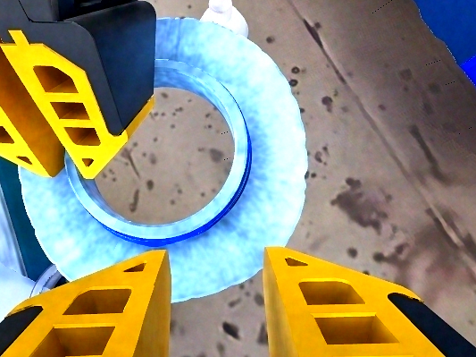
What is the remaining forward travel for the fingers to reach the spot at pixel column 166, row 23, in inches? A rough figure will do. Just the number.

4

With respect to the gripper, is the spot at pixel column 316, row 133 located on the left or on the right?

right

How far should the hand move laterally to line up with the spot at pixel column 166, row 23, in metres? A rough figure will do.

0.02 to the left

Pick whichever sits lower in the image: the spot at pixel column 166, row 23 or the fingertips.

the fingertips

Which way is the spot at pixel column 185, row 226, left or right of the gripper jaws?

left

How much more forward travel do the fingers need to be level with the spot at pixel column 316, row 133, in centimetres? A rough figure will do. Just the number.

20

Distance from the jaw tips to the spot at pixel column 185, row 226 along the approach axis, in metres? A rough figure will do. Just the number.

0.03

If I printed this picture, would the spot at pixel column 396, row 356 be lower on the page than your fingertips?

yes

